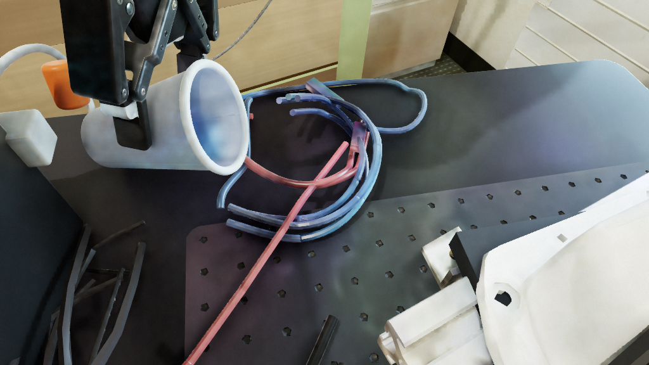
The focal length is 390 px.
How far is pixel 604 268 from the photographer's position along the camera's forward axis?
0.16 metres

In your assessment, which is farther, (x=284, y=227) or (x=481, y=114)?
(x=481, y=114)

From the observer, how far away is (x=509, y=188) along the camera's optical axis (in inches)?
12.84

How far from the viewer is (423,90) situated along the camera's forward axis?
41.8cm

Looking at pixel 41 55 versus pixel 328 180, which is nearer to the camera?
pixel 328 180

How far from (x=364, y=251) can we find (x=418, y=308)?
0.08 m

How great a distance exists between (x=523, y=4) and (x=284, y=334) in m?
1.40

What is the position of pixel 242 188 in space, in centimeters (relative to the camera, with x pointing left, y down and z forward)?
(7.0, 0.5, 33.1)

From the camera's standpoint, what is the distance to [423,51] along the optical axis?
58.67 inches

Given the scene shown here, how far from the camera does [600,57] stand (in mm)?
1003

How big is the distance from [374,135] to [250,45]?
2.325 ft

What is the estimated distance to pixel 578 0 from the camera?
3.283 ft

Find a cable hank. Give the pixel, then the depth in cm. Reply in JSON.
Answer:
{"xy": [305, 217], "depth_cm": 28.7}

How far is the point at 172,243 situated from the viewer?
29.7 cm

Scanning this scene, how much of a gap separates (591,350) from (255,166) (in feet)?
0.80

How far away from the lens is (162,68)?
872 millimetres

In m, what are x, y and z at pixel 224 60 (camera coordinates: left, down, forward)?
(0.239, -0.292, 0.933)

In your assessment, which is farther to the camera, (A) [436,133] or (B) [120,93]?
(A) [436,133]
